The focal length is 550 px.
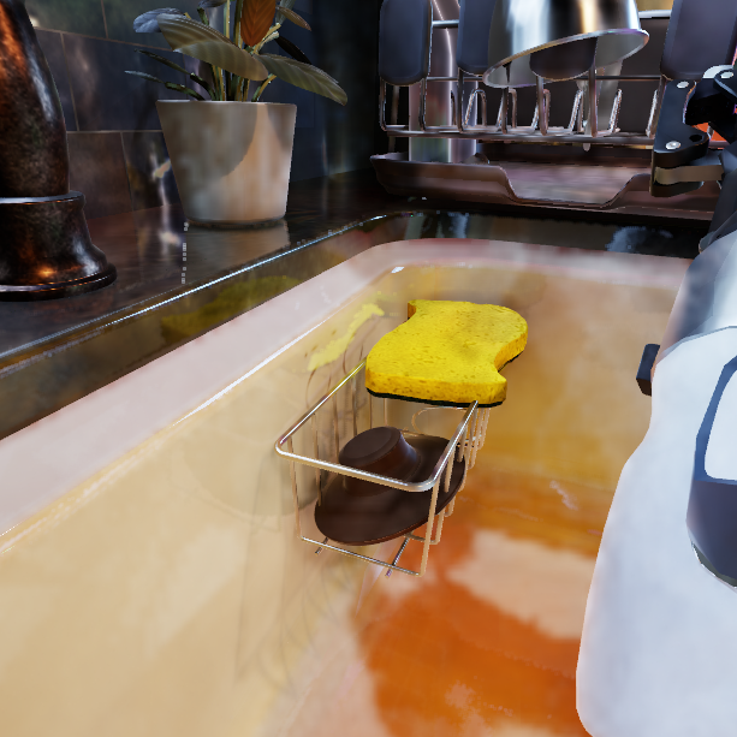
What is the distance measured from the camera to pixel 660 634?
13.5 centimetres

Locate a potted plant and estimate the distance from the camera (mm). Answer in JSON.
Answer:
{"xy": [229, 168], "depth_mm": 296}

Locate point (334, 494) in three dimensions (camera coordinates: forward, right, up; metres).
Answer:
(0.286, -0.017, -0.065)

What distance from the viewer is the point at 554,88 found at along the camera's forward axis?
633 millimetres

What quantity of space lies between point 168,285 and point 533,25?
23.3cm

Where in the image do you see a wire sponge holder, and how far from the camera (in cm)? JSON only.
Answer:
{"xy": [376, 477], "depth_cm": 22.0}

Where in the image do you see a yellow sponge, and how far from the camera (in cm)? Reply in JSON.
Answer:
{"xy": [412, 357], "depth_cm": 29.7}

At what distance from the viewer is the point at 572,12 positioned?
28.0 cm

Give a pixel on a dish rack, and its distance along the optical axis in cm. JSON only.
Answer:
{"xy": [715, 37], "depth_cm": 30.7}

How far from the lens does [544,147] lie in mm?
708

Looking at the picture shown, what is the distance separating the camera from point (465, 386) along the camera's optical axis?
0.898 ft

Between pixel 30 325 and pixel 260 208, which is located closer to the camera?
pixel 30 325

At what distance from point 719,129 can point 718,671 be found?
27.2 centimetres

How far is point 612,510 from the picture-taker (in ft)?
0.59

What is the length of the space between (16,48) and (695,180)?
280mm

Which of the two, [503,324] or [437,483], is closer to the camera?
[437,483]

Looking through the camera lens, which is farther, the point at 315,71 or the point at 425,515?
the point at 315,71

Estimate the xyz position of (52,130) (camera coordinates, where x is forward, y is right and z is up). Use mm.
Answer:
(177, -102, 77)

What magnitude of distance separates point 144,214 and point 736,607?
1.138 feet

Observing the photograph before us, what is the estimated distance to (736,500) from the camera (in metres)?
0.11

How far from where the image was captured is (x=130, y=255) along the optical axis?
0.24 m
